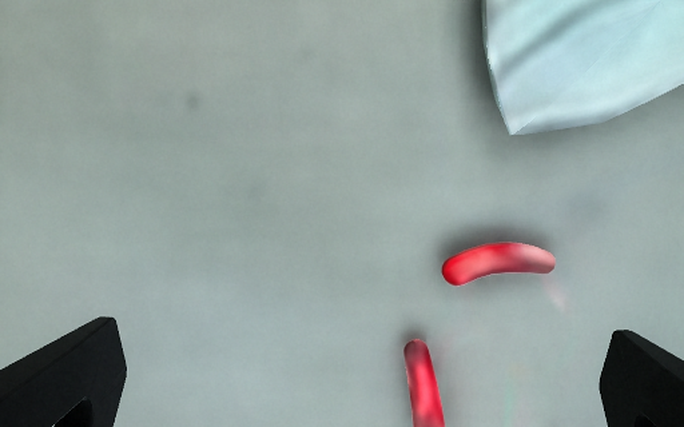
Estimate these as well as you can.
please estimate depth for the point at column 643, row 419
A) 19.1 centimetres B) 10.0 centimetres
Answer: B)
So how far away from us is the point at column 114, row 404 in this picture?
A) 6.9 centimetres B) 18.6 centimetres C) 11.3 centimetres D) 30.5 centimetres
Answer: C)
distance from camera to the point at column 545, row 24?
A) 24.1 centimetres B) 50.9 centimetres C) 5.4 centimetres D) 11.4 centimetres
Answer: D)
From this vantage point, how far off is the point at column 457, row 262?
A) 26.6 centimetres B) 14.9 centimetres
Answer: B)
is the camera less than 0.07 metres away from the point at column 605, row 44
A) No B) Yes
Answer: A)
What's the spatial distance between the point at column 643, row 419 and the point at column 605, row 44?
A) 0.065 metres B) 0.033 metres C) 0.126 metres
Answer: A)
